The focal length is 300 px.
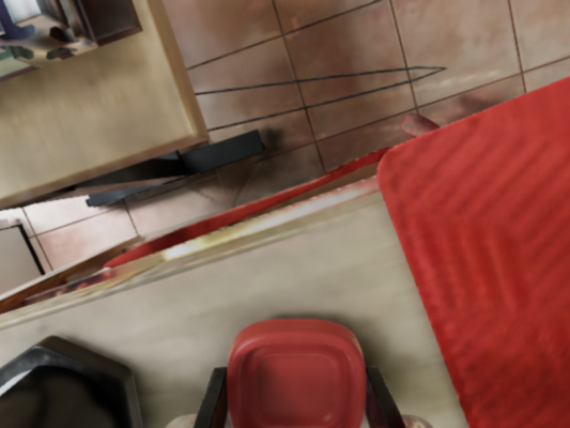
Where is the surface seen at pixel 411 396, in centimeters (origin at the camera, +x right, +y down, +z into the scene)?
(6.9, 10.0, 16.2)

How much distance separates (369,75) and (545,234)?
970mm

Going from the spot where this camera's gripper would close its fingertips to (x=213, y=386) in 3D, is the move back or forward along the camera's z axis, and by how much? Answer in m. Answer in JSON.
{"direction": "back", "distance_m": 0.023}

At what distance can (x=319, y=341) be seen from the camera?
13.5 cm

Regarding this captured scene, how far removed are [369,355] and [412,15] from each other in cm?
112.2

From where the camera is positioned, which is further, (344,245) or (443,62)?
(443,62)

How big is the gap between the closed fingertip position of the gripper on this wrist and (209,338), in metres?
0.049

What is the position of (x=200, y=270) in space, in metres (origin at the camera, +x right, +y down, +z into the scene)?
(-0.043, 0.028, 0.151)

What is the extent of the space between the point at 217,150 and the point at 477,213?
34.99 inches

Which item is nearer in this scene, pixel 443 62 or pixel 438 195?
pixel 438 195

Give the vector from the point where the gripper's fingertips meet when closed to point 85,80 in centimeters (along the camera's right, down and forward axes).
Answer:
(-13.0, -16.6, 3.0)

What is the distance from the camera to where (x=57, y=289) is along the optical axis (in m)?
0.581

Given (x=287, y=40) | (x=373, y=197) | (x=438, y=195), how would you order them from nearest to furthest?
(x=438, y=195)
(x=373, y=197)
(x=287, y=40)

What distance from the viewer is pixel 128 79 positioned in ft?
0.604

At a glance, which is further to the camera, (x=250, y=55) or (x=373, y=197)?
(x=250, y=55)

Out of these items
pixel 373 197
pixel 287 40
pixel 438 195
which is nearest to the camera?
pixel 438 195

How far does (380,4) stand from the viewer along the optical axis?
3.087ft

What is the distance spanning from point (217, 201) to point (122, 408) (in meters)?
0.925

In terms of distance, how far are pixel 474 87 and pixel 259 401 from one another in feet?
3.840

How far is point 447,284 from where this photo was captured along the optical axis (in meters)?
0.147

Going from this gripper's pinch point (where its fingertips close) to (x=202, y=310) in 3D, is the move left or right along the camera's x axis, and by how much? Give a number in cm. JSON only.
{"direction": "left", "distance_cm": 4.8}

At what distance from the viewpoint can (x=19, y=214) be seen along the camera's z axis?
1.069 metres

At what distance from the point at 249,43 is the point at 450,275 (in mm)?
1026

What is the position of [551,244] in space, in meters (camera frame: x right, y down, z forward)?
(0.129, 0.015, 0.143)

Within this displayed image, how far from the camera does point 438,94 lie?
984mm

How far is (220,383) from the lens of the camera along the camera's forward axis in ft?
0.436

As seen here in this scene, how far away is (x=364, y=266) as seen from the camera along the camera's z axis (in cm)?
14.9
